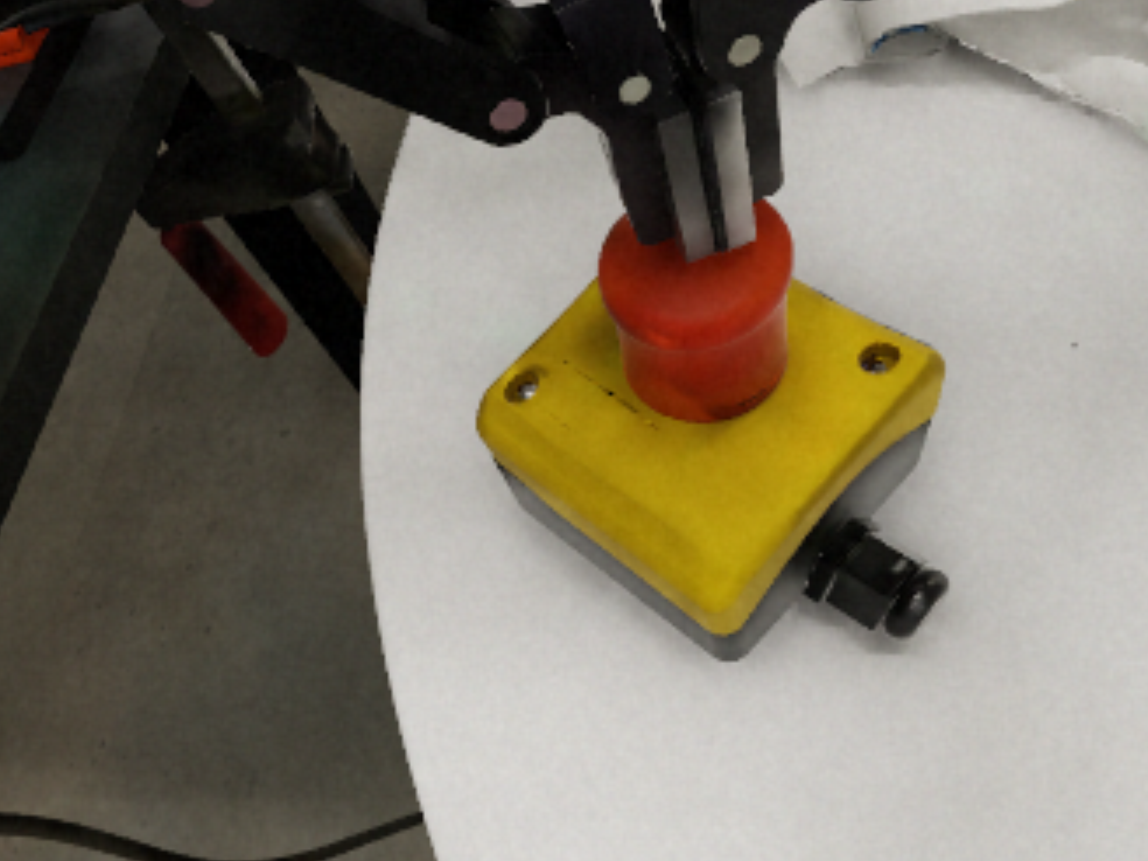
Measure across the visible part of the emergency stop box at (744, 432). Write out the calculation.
Actual span ~ 10.2 cm
Edge pixels: (574, 300), (947, 589)
Apparent span = sqrt((947 - 574)**2 + (589 - 300)**2) = 472 px
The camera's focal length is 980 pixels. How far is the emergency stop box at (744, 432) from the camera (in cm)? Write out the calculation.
Depth = focal length * actual span / apparent span = 980 * 10.2 / 472 = 21.2 cm
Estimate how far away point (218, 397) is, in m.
1.324
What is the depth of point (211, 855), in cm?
98.6
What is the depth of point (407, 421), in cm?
30.8
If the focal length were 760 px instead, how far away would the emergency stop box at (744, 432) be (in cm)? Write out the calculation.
Depth = focal length * actual span / apparent span = 760 * 10.2 / 472 = 16.4 cm
